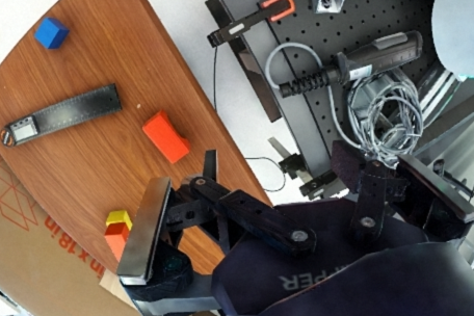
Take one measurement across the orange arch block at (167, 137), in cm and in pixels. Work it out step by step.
Physical span ≈ 6.2 cm
Edges: (151, 117), (182, 156)
Apparent span = √((182 - 151)² + (156 - 117)²) = 50 px
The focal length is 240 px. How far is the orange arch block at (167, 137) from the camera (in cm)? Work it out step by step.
Distance = focal length · physical span / apparent span = 240 · 6.2 / 50 = 29.8 cm
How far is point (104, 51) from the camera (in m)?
0.258
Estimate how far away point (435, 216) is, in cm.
7.3
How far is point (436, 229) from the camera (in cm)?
7.2
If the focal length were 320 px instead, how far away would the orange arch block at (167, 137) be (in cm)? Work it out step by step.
Distance = focal length · physical span / apparent span = 320 · 6.2 / 50 = 39.7 cm
